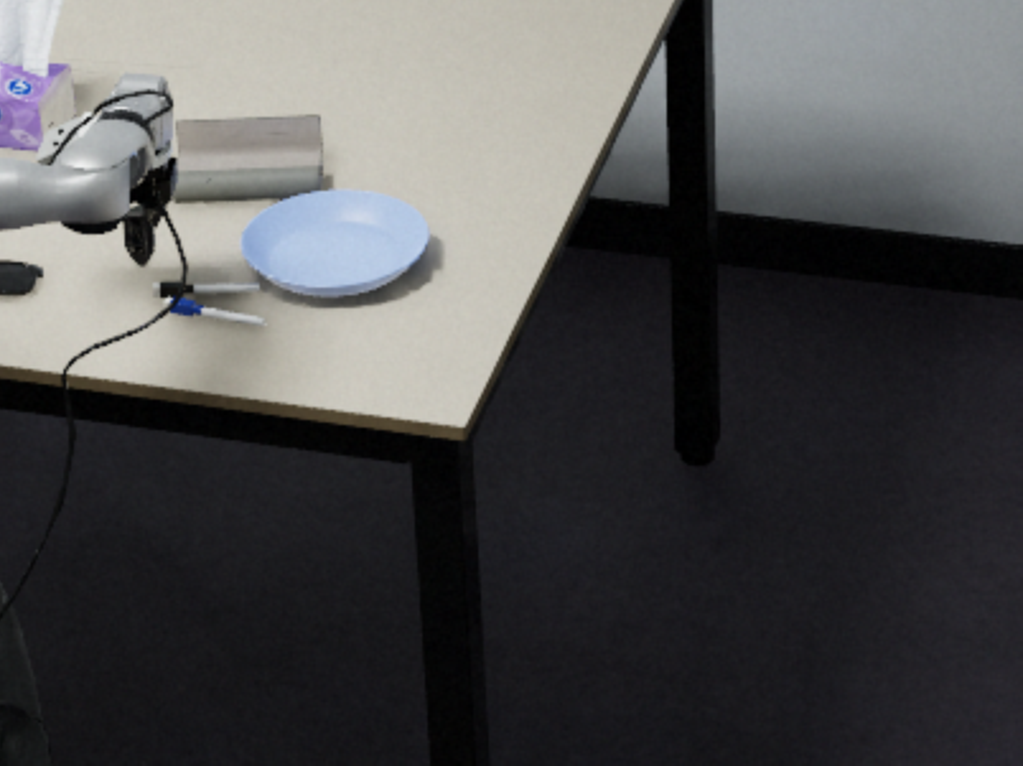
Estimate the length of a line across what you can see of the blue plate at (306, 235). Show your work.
Physical size ≈ 18.4 cm
Edges: (242, 243), (426, 243)
Size in the image = 426 - 242 = 184 px
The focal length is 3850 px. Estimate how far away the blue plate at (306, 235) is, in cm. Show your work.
Depth = focal length · physical size / size in the image = 3850 · 18.4 / 184 = 385.0 cm
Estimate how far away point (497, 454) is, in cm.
490.1
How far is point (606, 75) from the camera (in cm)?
412.6
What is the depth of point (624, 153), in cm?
523.8
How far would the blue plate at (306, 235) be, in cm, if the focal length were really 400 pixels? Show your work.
Depth = focal length · physical size / size in the image = 400 · 18.4 / 184 = 40.0 cm
